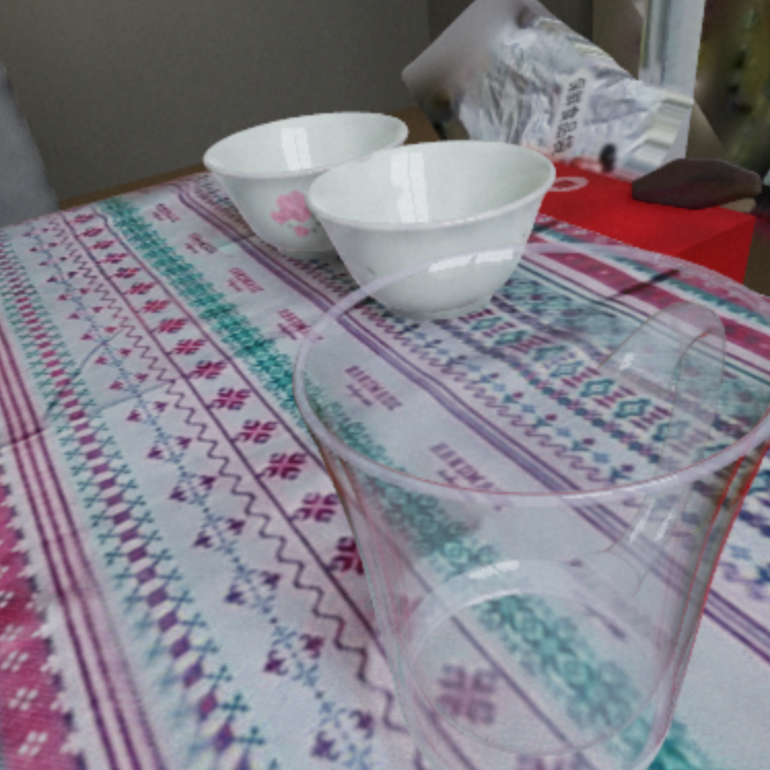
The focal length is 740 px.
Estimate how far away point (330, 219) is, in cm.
29.3
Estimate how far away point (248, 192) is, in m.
0.363
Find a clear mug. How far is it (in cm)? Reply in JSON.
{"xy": [548, 645], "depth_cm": 11.4}
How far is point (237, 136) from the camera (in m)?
0.412
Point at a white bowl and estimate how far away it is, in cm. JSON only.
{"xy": [285, 159], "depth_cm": 42.9}
